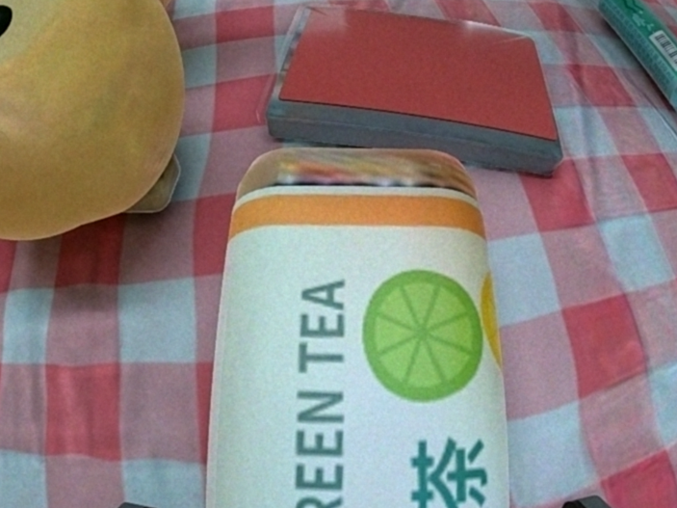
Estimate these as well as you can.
**From the camera, how far is the long toy at (672,63)? [inches] Leave out the unit.**
6.5

**I want to know how far the tea bottle at (369,283) is from the camera. [inches] Leave out the unit.**
3.1

**Please report the distance between the lens and the yellow duck toy at (98,110). [inches] Leave out the unit.**
3.4

**Please compute the straight-line distance between the tea bottle at (369,283) and the yellow duck toy at (98,110). [inches] Leave out the unit.**
2.9

**What is the distance between the camera and the surface at (262,316)? [inches] Leave out the unit.**
3.0

**does the surface at (389,249) exceed 2.5 inches in distance from the camera
(Y/N)**
Y

**depth of the surface at (118,64)
[inches] Leave out the unit.**
3.4

**What's the distance from my viewpoint to the surface at (56,266)? [inches] Leave out the unit.**
5.7

